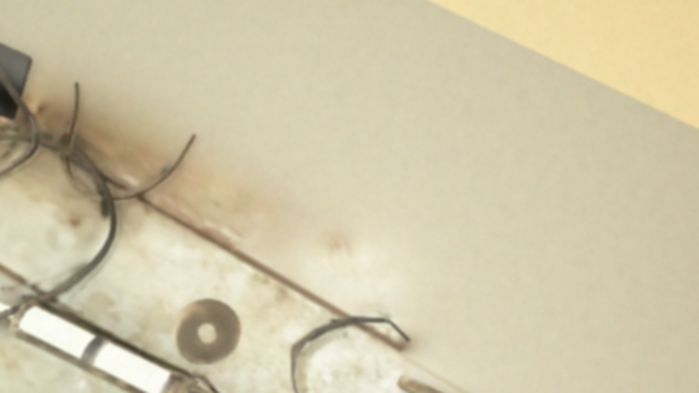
The grinding disc: how wide?
Answer: roughly 0.09 m
